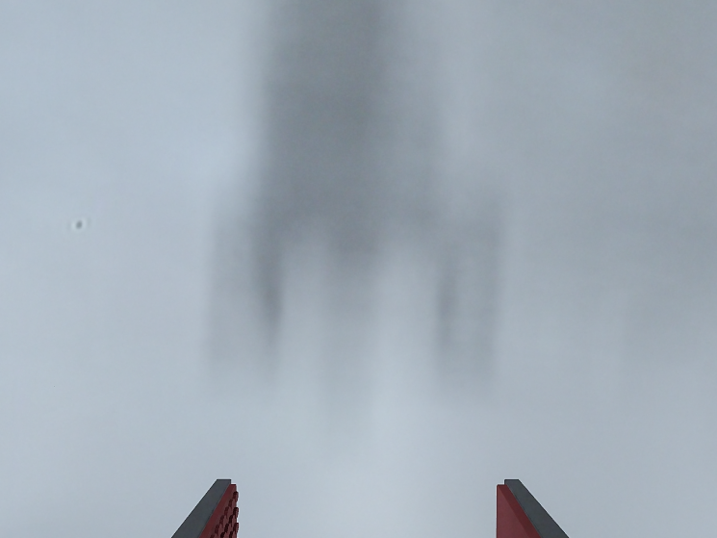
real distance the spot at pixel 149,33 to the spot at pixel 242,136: 76 mm
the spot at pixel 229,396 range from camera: 228 mm
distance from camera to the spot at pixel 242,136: 223 mm
